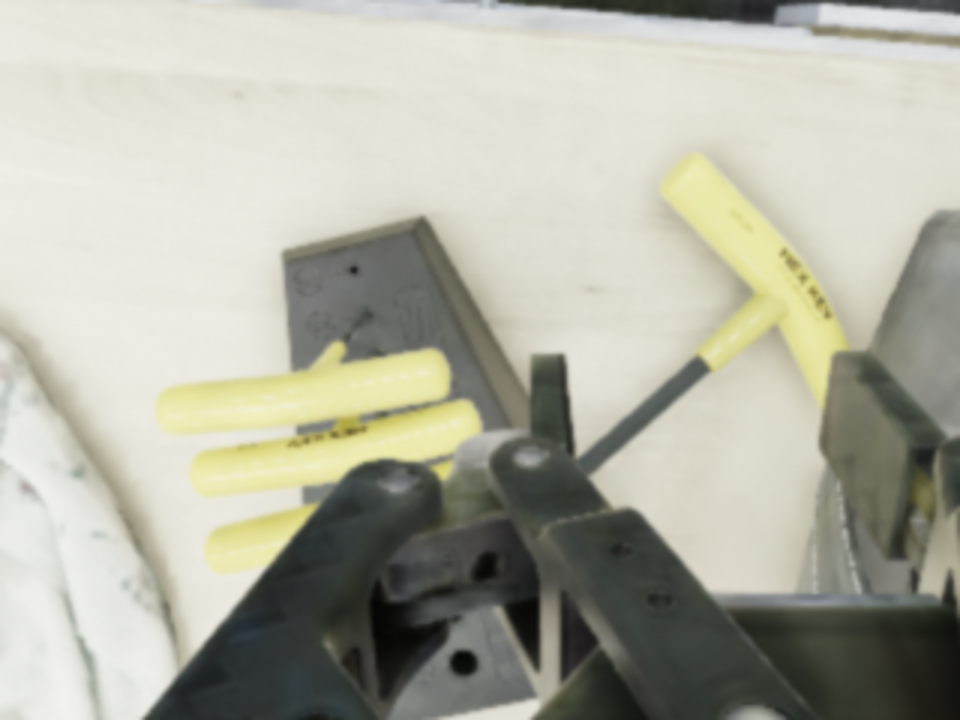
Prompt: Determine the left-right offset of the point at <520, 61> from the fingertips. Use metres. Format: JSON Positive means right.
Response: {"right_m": -0.035}

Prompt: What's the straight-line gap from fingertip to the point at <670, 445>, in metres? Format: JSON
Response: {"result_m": 0.195}

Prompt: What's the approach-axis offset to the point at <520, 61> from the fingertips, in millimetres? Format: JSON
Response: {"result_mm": 167}

